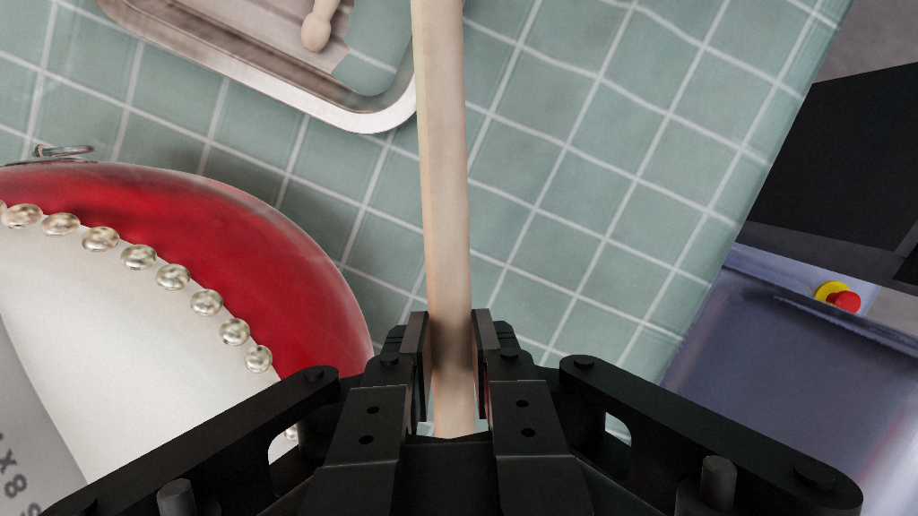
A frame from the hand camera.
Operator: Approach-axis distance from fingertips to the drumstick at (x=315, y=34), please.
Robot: To be level with the drumstick at (x=315, y=34), the gripper must still advance 10.4 centimetres.
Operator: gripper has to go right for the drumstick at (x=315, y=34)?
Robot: no
